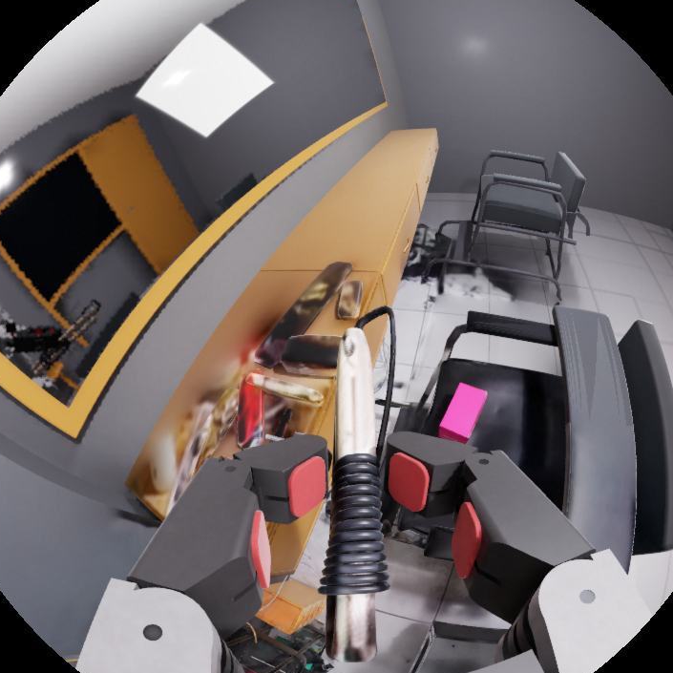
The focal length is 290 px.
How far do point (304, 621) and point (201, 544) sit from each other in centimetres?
113.1

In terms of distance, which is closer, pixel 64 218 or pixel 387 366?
pixel 64 218

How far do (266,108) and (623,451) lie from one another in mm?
1142

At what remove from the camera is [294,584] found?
861 mm

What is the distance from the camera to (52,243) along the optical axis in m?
0.252

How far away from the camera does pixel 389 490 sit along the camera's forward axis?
0.160m

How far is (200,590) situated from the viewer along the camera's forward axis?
57 mm

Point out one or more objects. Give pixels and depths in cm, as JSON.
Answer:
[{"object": "flat red bar", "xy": [256, 400], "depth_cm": 45.5}, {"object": "grey armchair", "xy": [538, 200], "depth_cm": 118.9}, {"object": "pink box", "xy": [460, 420], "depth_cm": 56.4}]

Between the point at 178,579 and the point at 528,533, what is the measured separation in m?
0.119

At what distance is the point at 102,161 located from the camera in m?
0.291

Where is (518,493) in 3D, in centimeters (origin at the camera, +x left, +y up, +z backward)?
(-8.1, -6.9, -9.6)

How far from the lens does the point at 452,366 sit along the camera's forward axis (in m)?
0.739

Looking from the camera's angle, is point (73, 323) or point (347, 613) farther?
point (73, 323)

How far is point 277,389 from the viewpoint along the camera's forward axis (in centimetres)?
44.8

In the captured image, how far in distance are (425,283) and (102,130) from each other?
1859mm

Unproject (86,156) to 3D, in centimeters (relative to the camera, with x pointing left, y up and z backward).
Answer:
(38.6, 28.3, -26.1)

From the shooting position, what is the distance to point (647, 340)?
356 mm

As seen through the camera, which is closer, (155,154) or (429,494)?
(429,494)
